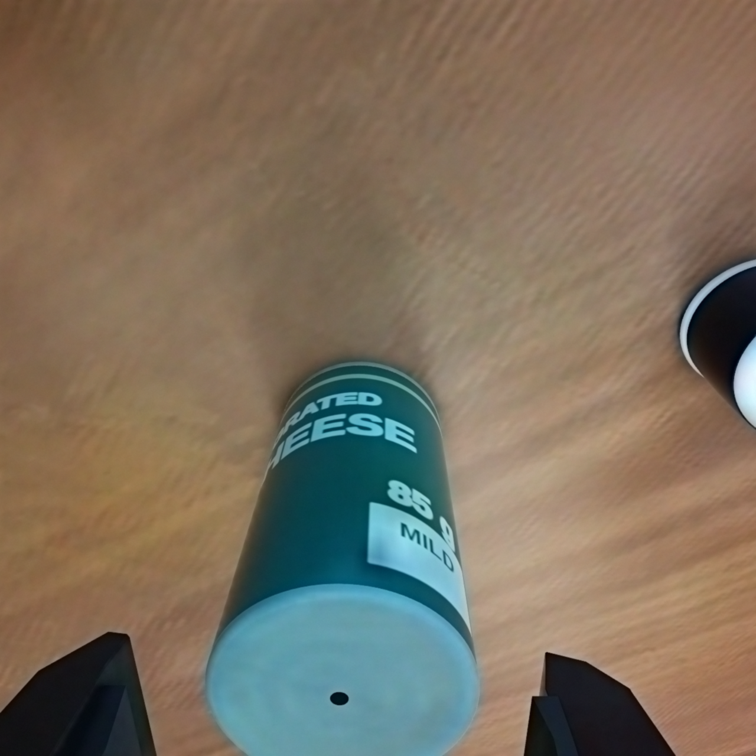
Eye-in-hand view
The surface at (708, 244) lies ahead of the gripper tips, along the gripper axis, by 3 inches.
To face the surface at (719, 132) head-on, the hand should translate 3 inches right and 3 inches up.
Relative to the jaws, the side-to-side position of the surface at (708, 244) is 3 inches right.
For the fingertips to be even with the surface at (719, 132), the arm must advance 3 inches.
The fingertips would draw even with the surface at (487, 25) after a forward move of 3 inches.
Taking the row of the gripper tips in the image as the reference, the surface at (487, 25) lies above it.
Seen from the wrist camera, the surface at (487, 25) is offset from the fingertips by 1 inch right.
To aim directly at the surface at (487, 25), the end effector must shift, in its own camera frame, up.
